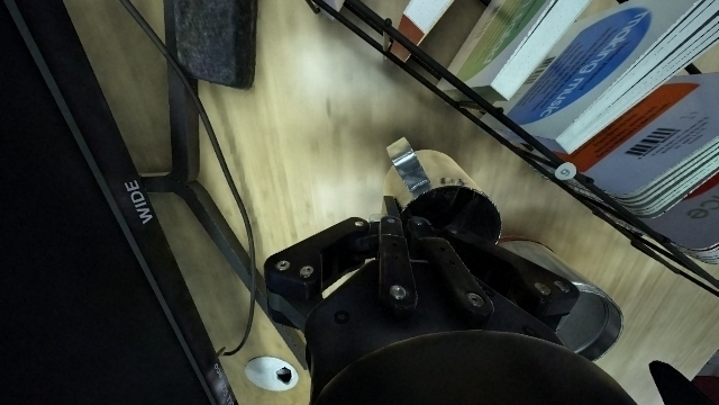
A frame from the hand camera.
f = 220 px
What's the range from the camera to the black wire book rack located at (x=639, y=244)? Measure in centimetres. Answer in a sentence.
The range from the camera to the black wire book rack located at (x=639, y=244) is 19.9 centimeters.

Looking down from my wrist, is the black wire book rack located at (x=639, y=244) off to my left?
no

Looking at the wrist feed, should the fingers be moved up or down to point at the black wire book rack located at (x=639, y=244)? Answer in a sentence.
Seen from the hand camera, aiming at the black wire book rack located at (x=639, y=244) calls for a shift down.

